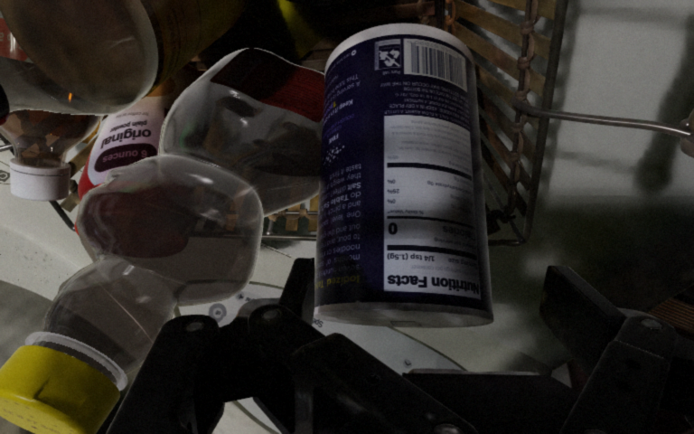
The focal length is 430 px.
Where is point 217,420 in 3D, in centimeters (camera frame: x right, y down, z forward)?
(-3.3, 5.2, 10.9)

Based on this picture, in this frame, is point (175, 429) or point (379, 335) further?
point (379, 335)

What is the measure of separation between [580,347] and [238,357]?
4.05 inches

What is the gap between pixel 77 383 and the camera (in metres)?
0.127

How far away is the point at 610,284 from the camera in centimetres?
38.6

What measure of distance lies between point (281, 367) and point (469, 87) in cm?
16.4

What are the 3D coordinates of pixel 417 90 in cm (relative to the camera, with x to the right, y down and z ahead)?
(3.2, -5.7, 19.5)

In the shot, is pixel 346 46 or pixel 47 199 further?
pixel 47 199

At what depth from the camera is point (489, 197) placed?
1.152 feet

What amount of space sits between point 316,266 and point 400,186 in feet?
0.182

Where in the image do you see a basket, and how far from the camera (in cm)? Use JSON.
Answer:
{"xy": [511, 65], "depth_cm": 20.9}

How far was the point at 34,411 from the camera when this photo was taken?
0.401ft

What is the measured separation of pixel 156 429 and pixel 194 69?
0.881 feet

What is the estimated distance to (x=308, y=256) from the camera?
44.3 centimetres

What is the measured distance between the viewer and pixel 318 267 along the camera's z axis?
7.79 inches

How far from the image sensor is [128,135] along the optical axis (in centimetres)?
25.0

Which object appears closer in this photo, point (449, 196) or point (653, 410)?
point (653, 410)

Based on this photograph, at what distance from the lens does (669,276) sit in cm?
36.6
